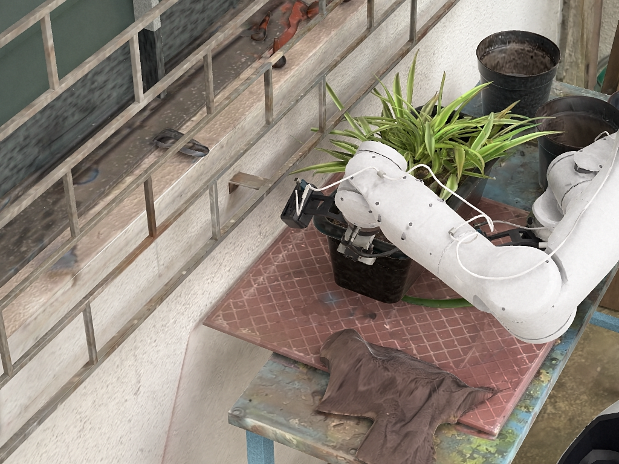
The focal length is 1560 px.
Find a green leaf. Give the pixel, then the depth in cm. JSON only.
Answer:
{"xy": [454, 302], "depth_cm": 255.9}

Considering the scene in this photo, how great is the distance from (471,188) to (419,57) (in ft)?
1.799

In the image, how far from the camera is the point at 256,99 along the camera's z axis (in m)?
2.511

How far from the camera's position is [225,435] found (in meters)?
2.799

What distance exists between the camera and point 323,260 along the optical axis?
8.697 feet

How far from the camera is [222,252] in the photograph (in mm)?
2562

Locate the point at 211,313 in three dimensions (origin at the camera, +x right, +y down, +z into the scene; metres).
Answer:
(-0.160, 0.134, 2.549)

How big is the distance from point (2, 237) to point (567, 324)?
0.795m

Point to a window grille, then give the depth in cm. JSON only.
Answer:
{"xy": [29, 19], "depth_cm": 177.9}

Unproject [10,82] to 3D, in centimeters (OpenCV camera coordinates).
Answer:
(-41.8, -20.9, 218.4)

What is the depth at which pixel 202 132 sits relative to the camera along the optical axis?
2.434 metres

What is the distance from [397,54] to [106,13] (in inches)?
24.96

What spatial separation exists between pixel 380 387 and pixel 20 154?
647mm

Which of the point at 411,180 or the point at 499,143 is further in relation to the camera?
the point at 499,143

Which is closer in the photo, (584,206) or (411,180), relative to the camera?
(584,206)

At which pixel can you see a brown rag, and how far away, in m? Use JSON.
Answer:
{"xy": [411, 405], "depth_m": 2.374}

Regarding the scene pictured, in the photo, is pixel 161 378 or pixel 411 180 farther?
pixel 161 378

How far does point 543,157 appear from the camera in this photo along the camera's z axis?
9.071 ft

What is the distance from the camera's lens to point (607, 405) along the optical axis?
3436mm

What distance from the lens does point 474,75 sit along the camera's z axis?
3348 millimetres

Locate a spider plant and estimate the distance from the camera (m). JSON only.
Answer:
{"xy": [518, 141], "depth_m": 2.598}
